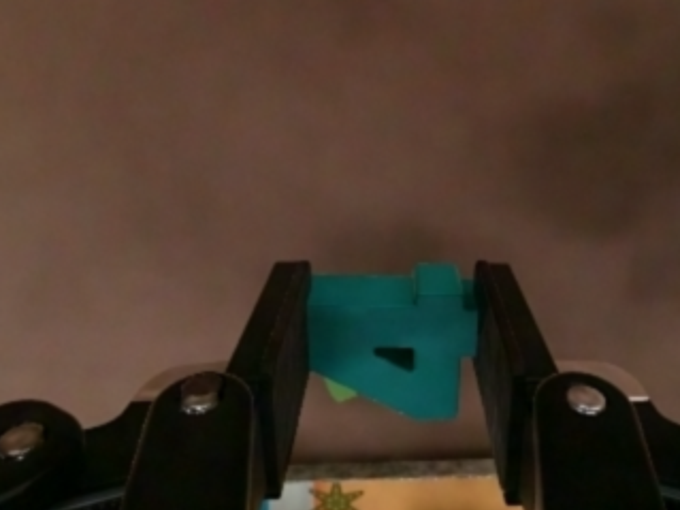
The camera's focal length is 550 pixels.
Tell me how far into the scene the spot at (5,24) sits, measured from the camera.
Around 14.2 cm
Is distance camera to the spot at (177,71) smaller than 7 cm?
No
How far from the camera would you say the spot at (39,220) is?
Around 16.5 cm
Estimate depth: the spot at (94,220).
Around 16.3 cm
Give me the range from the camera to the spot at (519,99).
Around 13.6 cm
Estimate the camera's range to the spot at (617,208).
Around 14.6 cm
